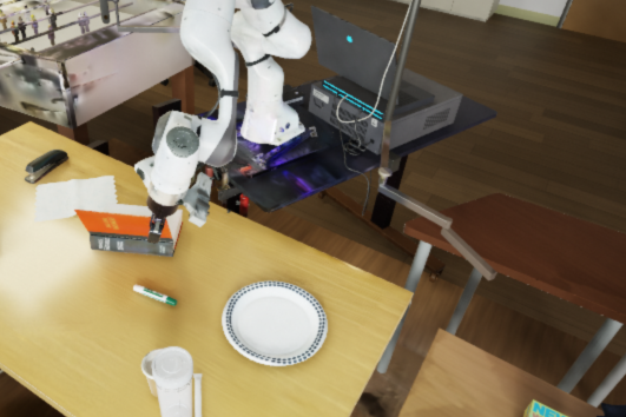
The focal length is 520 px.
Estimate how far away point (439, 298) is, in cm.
243.2
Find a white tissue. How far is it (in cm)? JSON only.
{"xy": [47, 205], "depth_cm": 161.2}
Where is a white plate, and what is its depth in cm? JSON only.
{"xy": [274, 320], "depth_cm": 131.9}
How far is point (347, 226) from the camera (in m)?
2.802
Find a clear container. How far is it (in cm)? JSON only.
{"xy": [178, 409], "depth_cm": 102.4}
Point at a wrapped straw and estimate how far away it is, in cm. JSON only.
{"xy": [197, 395], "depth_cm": 114.0}
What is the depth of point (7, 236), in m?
1.499
